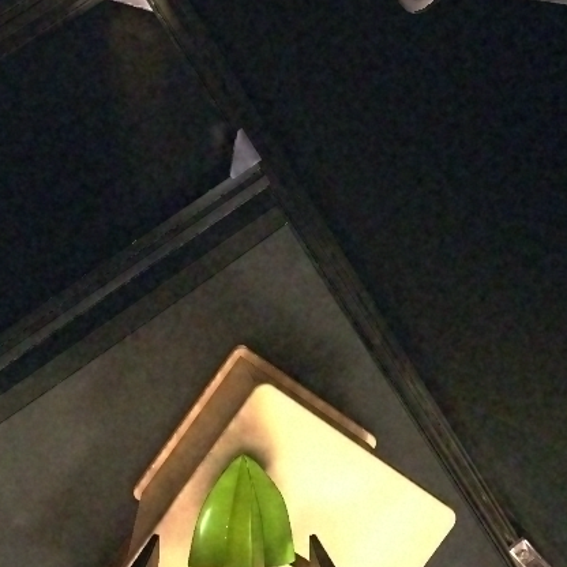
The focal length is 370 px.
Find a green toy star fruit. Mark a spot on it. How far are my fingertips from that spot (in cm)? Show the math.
Where the fingertips would meet: pixel (234, 546), depth ≈ 17.1 cm
Green toy star fruit: pixel (255, 530), depth ≈ 16.4 cm
Ahead = object depth - fingertip depth = 16.4 - 17.1 = -0.7 cm
Right of the fingertips ≈ 0.9 cm
Down from the fingertips ≈ -1.2 cm
Total distance = √(ahead² + right² + down²) = √((-0.7)² + 0.9² + (-1.2)²) = 1.7 cm
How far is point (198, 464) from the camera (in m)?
0.20
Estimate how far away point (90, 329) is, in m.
0.29
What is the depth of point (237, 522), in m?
0.17
